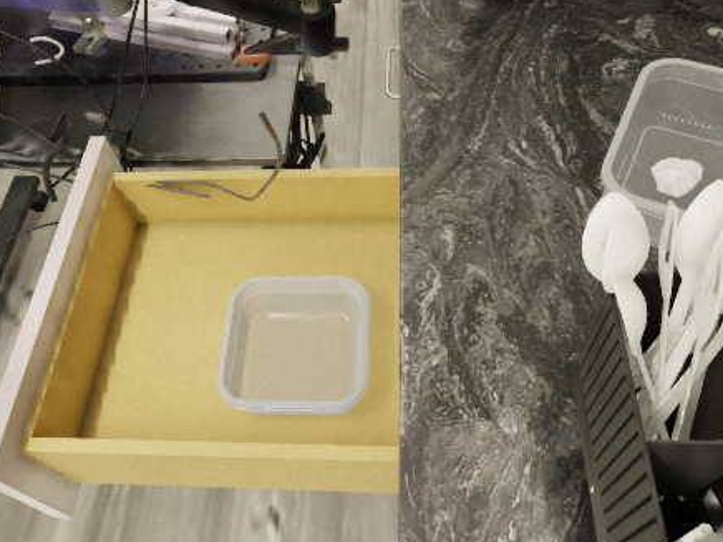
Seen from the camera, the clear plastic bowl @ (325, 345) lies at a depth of 69.0cm.
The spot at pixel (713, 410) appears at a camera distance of 35.4cm.
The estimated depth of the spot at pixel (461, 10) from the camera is 75.3cm.
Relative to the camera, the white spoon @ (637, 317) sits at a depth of 33.1cm.
